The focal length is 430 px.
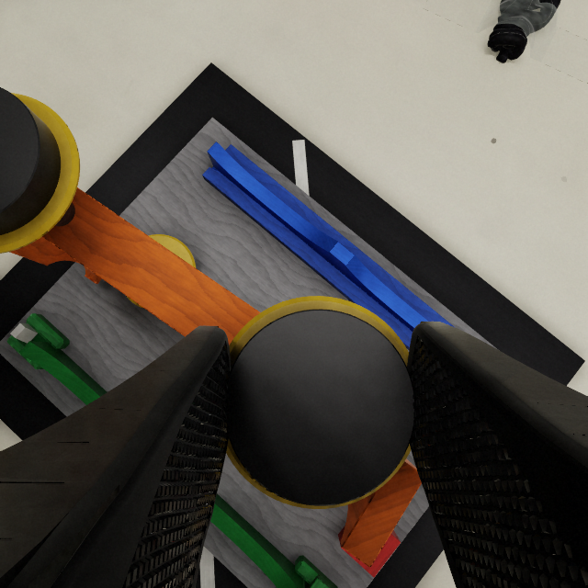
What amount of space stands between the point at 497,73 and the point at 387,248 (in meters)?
0.147

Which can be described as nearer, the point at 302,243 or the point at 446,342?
the point at 446,342

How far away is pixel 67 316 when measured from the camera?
0.254 m

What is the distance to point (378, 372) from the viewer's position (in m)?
0.082

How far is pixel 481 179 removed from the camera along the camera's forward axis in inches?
11.07

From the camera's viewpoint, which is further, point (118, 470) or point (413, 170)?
point (413, 170)

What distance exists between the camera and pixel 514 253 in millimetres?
274

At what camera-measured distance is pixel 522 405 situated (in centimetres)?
4.8

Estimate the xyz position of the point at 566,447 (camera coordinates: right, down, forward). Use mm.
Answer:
(24, 14, 39)

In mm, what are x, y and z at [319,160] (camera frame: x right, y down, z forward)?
(16, -85, 275)

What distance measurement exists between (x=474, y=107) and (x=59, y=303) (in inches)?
11.49

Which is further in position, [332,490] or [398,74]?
[398,74]

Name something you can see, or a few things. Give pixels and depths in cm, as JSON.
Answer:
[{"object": "wheel", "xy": [315, 381], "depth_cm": 8.1}, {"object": "rail", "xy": [314, 238], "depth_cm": 24.4}]

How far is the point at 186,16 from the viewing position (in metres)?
0.299

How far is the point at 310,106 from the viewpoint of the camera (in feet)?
0.948

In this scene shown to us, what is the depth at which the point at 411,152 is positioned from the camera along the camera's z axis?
0.932ft

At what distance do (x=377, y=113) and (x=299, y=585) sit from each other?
281mm

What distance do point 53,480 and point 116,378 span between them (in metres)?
0.230
